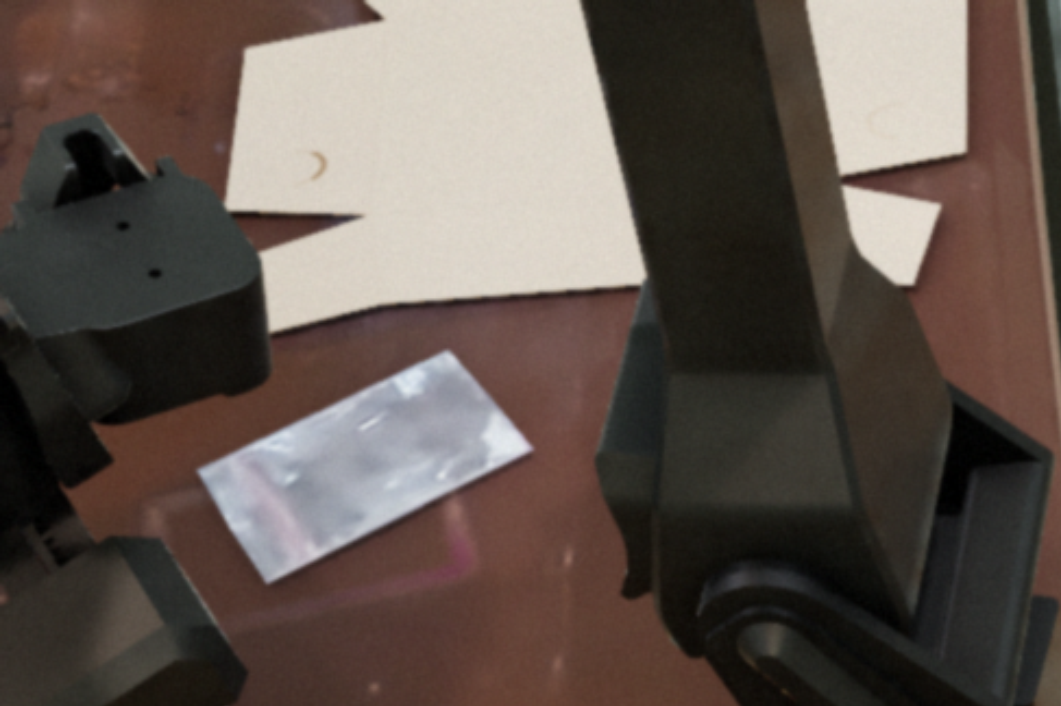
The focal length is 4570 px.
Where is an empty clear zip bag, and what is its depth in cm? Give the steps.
Pixel: (323, 495)
Edges: (231, 527), (489, 398)
Apparent size = sqrt((489 - 231)^2 + (527 - 398)^2) = 288 px
True size ≈ 7.7 cm
Distance = focal length * true size / apparent size = 4570 * 7.7 / 288 = 122.2 cm
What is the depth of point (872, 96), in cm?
126.9
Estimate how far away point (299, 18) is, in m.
1.32
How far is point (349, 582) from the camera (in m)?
1.17
